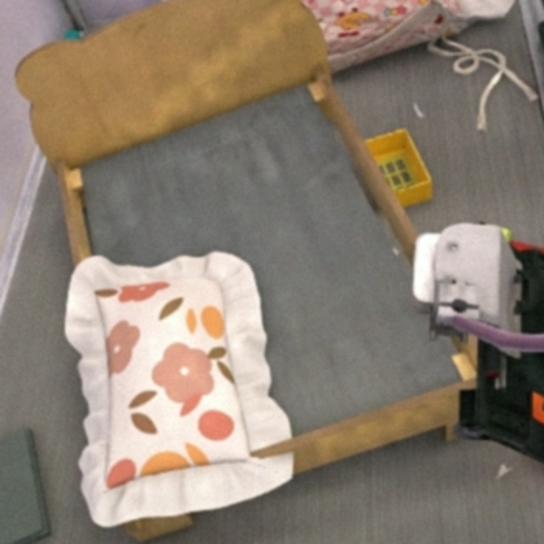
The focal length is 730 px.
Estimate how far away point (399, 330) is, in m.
0.741
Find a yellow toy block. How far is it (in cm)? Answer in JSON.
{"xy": [391, 148], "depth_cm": 96.8}
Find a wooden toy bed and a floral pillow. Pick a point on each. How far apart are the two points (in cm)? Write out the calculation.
Wooden toy bed: at (177, 143), depth: about 96.8 cm
Floral pillow: at (171, 411), depth: about 67.9 cm
Gap in the image plane: about 29.4 cm
Depth gap = 96.8 - 67.9 = 28.9 cm
Distance = sqrt(gap in the image plane^2 + depth gap^2) = sqrt(29.4^2 + 28.9^2) = 41.2 cm
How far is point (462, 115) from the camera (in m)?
0.981
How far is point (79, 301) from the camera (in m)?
0.803
